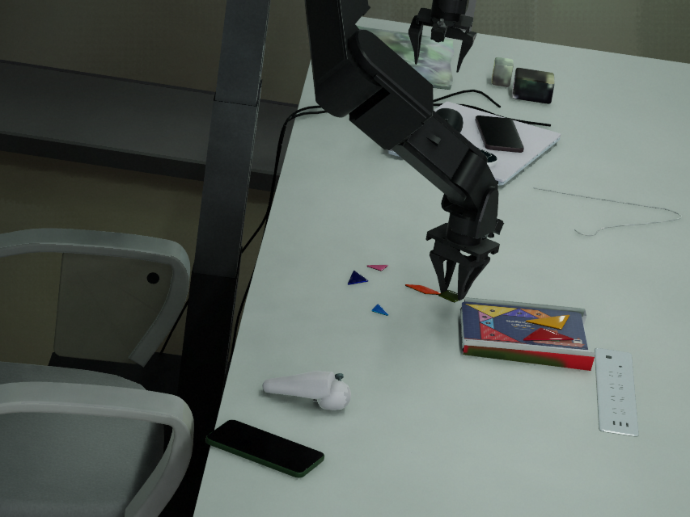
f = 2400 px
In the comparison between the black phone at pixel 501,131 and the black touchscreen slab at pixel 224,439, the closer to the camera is the black touchscreen slab.
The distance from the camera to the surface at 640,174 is 4.5 meters.
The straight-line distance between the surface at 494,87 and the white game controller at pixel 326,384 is 1.6 meters.
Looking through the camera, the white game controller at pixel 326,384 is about 3.5 meters away.
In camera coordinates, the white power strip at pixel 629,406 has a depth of 3.6 meters.
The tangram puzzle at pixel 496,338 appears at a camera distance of 3.7 meters.
